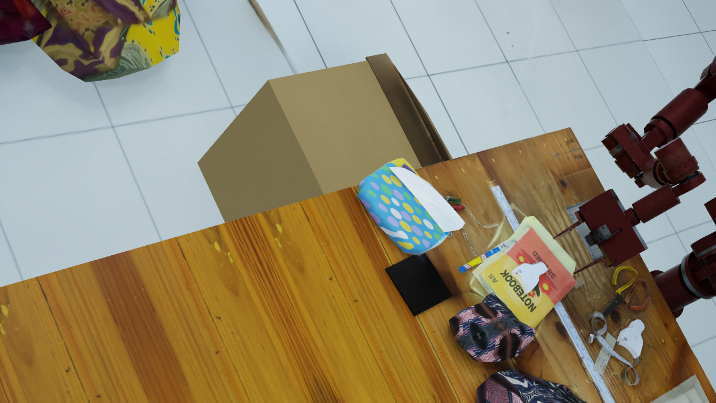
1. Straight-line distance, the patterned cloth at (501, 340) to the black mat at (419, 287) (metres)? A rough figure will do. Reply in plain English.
The distance is about 0.2 metres.
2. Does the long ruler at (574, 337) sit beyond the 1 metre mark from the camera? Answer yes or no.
yes
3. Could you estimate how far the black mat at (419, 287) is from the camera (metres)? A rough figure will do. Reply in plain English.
2.2 metres.
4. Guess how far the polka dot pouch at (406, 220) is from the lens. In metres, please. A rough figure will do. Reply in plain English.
About 2.2 metres from the camera.
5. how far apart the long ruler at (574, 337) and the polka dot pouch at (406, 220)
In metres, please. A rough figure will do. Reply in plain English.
I get 0.5 metres.
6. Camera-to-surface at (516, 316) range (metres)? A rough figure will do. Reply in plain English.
Roughly 2.3 metres from the viewpoint.
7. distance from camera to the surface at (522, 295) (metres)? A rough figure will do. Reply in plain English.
It's roughly 2.3 metres from the lens.
